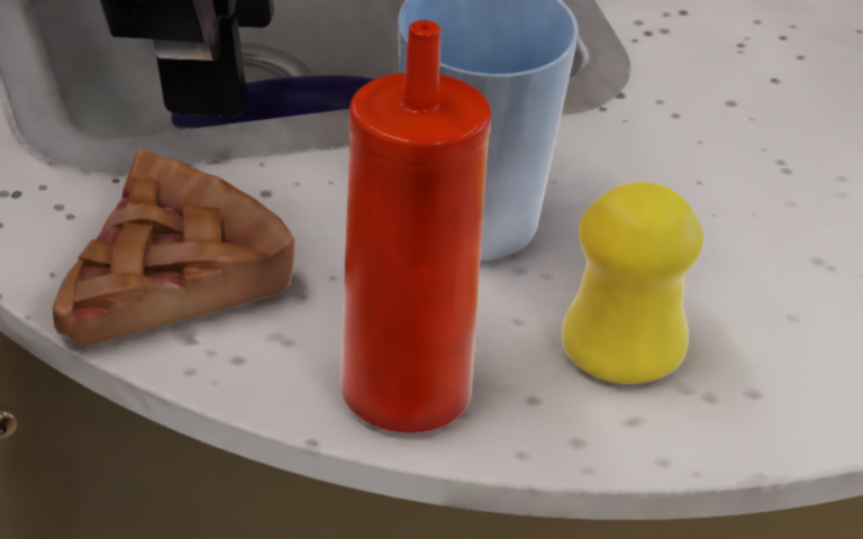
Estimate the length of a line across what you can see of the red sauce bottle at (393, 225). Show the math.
True span ≈ 3.4 cm
Endpoints: (346, 224), (481, 229)
Span in pixels = √((481 - 346)² + (229 - 224)²) = 135 px
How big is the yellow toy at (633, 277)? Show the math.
True span ≈ 5.4 cm
Endpoints: (618, 382), (648, 181)
Span in pixels = √((648 - 618)² + (382 - 181)²) = 203 px
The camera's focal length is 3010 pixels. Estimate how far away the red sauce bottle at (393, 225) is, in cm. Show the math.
Distance from the camera = focal length × true span / span in pixels = 3010 × 3.4 / 135 = 75.8 cm
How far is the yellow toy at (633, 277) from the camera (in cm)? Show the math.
Distance from the camera = focal length × true span / span in pixels = 3010 × 5.4 / 203 = 80.1 cm
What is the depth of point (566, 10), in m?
0.81
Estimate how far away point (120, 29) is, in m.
0.90
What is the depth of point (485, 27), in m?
0.83
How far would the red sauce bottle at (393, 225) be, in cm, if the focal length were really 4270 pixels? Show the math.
Distance from the camera = focal length × true span / span in pixels = 4270 × 3.4 / 135 = 107.5 cm
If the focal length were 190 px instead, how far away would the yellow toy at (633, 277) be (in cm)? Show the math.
Distance from the camera = focal length × true span / span in pixels = 190 × 5.4 / 203 = 5.1 cm
